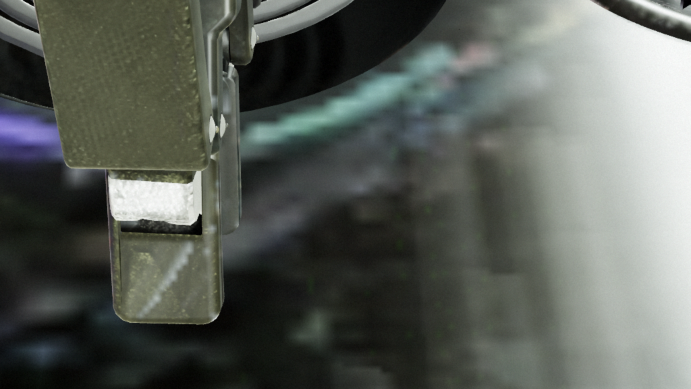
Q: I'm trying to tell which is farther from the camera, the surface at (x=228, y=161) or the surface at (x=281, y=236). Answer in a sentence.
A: Of the surface at (x=228, y=161) and the surface at (x=281, y=236), the one sitting further away is the surface at (x=281, y=236).
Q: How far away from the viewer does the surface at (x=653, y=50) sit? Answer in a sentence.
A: The surface at (x=653, y=50) has a depth from the camera of 0.761 m.
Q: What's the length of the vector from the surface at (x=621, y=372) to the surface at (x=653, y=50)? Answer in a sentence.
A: The surface at (x=653, y=50) lies at a distance from the surface at (x=621, y=372) of about 0.166 m.
